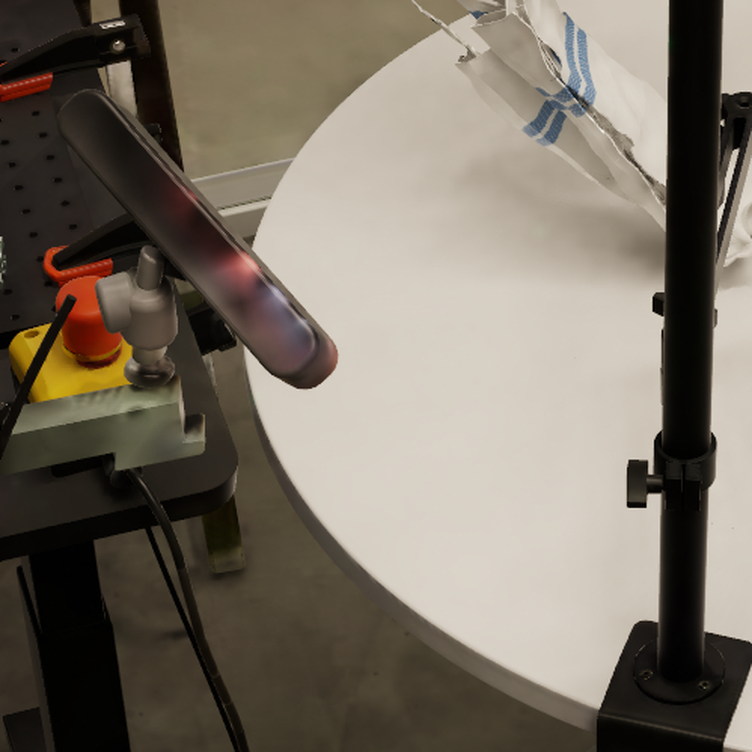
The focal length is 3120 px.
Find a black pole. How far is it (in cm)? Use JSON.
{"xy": [687, 407], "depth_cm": 172.1}
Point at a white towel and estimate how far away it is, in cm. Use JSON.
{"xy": [567, 71], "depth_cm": 203.8}
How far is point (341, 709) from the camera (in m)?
2.82
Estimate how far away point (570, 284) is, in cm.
216.9
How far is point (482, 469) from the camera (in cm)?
202.3
